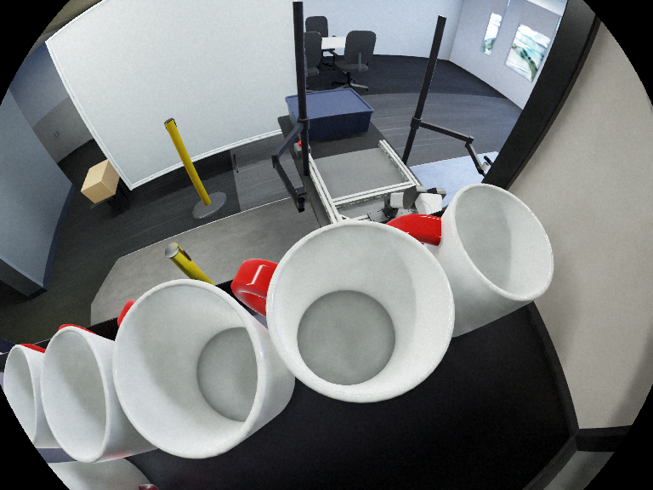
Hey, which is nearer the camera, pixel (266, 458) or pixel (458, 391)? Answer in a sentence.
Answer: That's pixel (266, 458).
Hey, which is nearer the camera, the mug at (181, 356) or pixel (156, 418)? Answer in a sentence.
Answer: Pixel (156, 418) is the nearer one.
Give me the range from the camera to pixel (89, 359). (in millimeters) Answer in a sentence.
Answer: I'd estimate 105 mm.
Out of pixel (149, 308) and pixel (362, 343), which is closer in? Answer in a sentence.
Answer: The closer one is pixel (149, 308).
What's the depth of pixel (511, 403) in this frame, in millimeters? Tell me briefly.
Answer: Around 141 mm.
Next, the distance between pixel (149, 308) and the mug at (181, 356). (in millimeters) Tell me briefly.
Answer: Approximately 60 mm.
